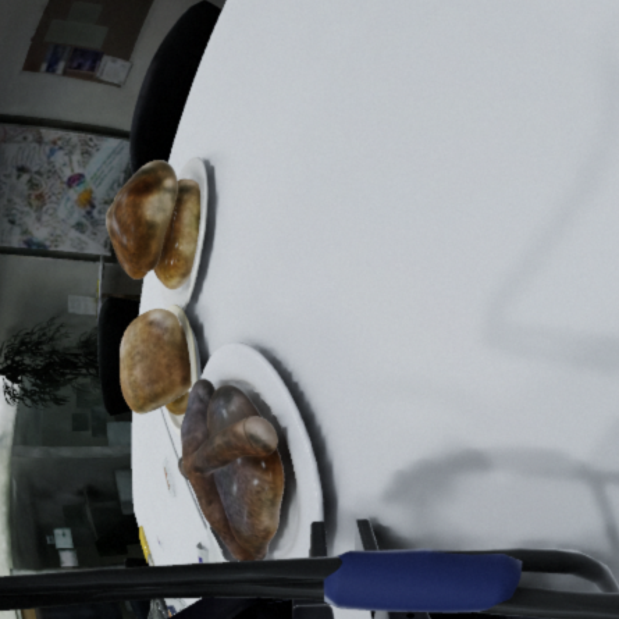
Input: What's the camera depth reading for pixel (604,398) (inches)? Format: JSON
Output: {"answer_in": 2.8}
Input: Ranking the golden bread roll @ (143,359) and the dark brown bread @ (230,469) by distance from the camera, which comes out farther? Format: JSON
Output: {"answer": "golden bread roll"}
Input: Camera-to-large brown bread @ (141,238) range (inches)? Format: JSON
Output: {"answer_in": 11.3}
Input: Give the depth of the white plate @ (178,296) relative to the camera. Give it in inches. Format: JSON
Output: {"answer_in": 14.7}
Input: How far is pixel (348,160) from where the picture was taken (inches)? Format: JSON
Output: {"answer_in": 6.5}
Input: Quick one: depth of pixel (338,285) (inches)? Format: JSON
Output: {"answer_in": 6.6}
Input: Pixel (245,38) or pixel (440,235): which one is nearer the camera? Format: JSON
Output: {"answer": "pixel (440,235)"}
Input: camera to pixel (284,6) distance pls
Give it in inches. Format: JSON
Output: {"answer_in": 9.3}
